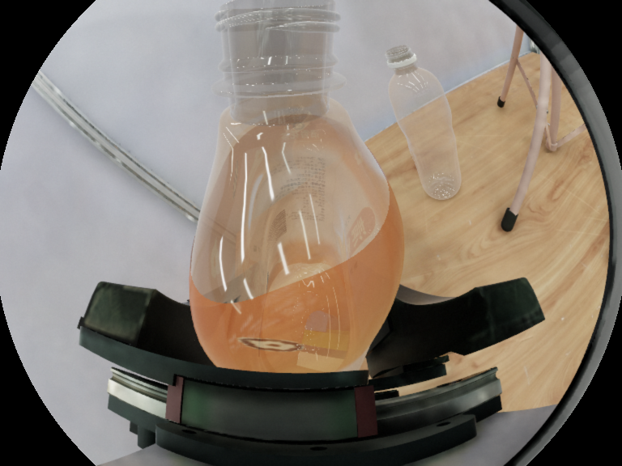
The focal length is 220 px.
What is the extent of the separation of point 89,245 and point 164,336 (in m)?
0.377

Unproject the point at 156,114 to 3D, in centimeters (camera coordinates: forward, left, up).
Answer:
(32.2, 31.6, 24.3)

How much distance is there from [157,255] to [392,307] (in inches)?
16.89

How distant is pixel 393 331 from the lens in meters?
0.074

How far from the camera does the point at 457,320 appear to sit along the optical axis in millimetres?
39

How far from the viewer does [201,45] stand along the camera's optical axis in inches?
10.16

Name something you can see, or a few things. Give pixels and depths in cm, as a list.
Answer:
- clear bottle (436, 150): 20.1 cm
- pink stand (530, 163): 13.5 cm

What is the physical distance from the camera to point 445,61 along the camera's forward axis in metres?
0.340

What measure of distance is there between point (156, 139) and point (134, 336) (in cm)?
49.9

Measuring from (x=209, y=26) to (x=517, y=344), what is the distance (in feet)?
2.079

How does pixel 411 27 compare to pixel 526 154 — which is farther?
pixel 411 27

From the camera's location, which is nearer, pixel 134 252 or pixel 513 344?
pixel 513 344

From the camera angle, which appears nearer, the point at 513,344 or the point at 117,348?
the point at 117,348

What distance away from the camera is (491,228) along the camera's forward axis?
0.208m

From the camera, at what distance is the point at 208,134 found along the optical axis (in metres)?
0.390

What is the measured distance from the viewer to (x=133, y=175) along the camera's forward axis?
36.2 centimetres

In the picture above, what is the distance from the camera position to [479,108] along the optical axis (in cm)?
29.6

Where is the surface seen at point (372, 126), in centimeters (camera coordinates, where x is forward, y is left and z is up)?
(45.4, -14.4, 24.8)
